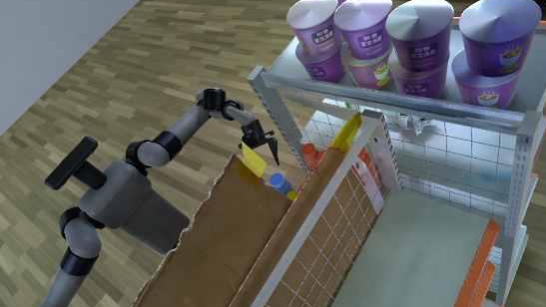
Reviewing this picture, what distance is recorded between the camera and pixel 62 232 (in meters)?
1.213

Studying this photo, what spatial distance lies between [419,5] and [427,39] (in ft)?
0.352

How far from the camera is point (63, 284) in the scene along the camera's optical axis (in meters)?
1.127

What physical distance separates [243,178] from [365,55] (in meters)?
0.419

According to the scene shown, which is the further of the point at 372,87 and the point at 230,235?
the point at 372,87

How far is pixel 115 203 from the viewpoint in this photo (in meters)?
1.227

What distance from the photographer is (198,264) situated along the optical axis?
81.3 centimetres

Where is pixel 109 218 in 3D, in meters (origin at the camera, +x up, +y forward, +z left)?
(-0.206, 1.226, 0.514)

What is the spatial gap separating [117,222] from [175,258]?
552 mm

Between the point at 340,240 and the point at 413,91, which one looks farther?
the point at 340,240

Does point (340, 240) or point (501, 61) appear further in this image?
point (340, 240)

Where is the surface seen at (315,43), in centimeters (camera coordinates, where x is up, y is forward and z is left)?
(28.2, 98.0, -11.0)

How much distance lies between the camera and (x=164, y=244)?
1.464m

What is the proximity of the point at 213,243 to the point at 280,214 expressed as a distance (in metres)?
0.183

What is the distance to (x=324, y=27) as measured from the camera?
0.943m

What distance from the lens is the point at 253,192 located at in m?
0.890

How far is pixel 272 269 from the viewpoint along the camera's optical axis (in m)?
0.915

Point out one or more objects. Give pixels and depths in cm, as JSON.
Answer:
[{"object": "noodle tub", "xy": [415, 28], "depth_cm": 78.4}]
